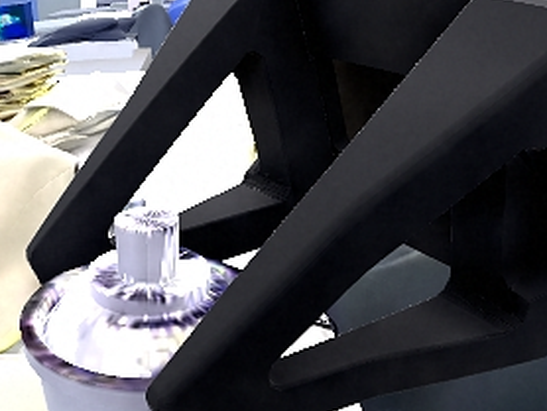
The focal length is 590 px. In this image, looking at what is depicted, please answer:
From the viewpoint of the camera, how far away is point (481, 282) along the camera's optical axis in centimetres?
10.2

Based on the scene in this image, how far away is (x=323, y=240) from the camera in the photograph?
71mm

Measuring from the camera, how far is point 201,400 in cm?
7.0

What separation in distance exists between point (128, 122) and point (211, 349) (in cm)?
4.9

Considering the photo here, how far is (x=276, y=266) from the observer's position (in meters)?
0.071

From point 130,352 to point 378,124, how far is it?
0.149ft

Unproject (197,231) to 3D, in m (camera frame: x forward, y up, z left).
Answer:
(0.119, -0.005, 0.015)

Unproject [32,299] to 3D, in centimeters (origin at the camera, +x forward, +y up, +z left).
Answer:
(9.1, -1.5, 4.0)

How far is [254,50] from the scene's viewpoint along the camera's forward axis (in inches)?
4.58

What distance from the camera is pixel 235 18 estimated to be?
11.0cm

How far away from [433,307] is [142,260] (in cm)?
5.2

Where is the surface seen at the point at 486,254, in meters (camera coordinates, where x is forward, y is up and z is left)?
(0.097, -0.007, -0.037)

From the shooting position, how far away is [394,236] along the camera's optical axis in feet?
0.246

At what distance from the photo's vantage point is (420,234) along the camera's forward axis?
0.440 ft

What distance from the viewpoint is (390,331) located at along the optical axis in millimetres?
94

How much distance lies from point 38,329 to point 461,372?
7.1 cm

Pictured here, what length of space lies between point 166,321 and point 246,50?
5.9 centimetres
